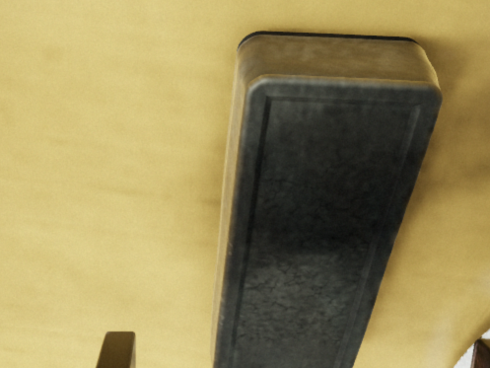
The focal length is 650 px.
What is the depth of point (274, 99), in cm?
16.4
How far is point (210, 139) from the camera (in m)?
0.204
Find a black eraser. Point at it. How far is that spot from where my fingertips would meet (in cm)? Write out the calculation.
Where the fingertips would meet: at (293, 351), depth: about 17.0 cm
Black eraser: at (300, 288), depth: about 20.9 cm
Ahead = object depth - fingertip depth = 20.9 - 17.0 = 3.9 cm
Right of the fingertips: about 1.0 cm
Down from the fingertips: about -1.3 cm
Total distance = sqrt(ahead^2 + right^2 + down^2) = sqrt(3.9^2 + 1.0^2 + (-1.3)^2) = 4.2 cm
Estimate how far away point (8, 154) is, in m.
0.211
